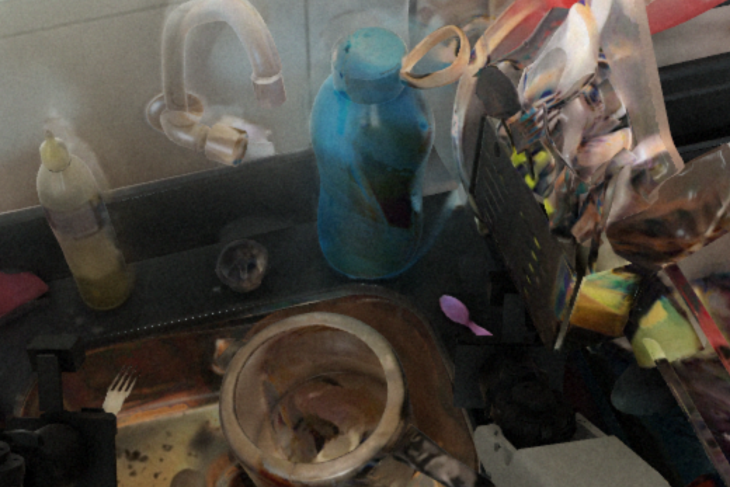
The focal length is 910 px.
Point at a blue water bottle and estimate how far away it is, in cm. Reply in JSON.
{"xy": [355, 209], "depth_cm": 95.3}
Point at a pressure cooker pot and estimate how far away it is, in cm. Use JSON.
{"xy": [294, 388], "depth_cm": 113.9}
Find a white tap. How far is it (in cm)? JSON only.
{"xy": [266, 80], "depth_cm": 70.0}
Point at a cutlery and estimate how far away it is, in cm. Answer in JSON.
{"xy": [586, 63], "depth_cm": 65.6}
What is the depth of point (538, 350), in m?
0.86
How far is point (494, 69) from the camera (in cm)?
68.5
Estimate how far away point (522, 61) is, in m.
0.70
